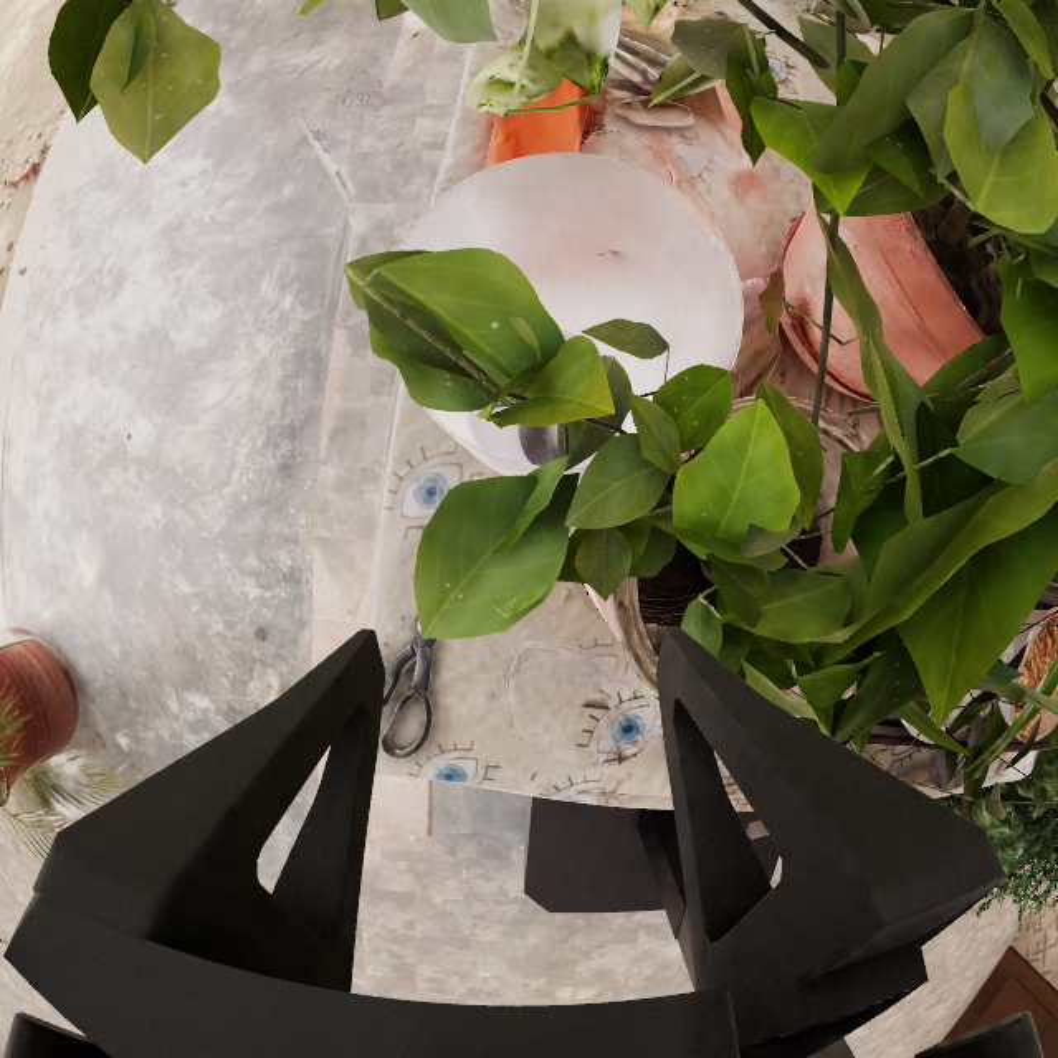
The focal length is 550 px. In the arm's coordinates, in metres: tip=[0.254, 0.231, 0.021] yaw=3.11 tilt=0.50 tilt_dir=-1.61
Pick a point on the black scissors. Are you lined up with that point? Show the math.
Black scissors: at (409, 657)
Where the gripper would land: (521, 597)
Error right in the picture: about -0.093 m
Error up in the picture: about -0.098 m
Picture right, in the arm's axes = (cos(yaw), sin(yaw)) = (cos(3.11), sin(3.11)) = (-1.000, 0.032)
Picture up, in the arm's axes = (-sin(yaw), cos(yaw)) = (-0.032, -1.000)
Move = error right * picture right + error up * picture up = -0.093 * (-1.000, 0.032) + (-0.098) * (-0.032, -1.000) = (0.096, 0.095) m
New position = tip + move = (0.254, 0.231) + (0.096, 0.095) = (0.350, 0.326) m
Distance to move = sqrt(0.096^2 + 0.095^2) = 0.135 m
Lined up (within 0.02 m)? 0.135 >= 0.02, so no
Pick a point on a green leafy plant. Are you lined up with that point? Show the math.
Green leafy plant: at (959, 528)
Where the gripper would land: (521, 597)
Error right in the picture: about 0.126 m
Error up in the picture: about 0.023 m
Picture right, in the arm's axes = (cos(yaw), sin(yaw)) = (cos(3.11), sin(3.11)) = (-1.000, 0.032)
Picture up, in the arm's axes = (-sin(yaw), cos(yaw)) = (-0.032, -1.000)
Move = error right * picture right + error up * picture up = 0.126 * (-1.000, 0.032) + 0.023 * (-0.032, -1.000) = (-0.127, -0.019) m
New position = tip + move = (0.254, 0.231) + (-0.127, -0.019) = (0.127, 0.212) m
Distance to move = sqrt((-0.127)^2 + (-0.019)^2) = 0.128 m
Lined up (within 0.02 m)? 0.128 >= 0.02, so no
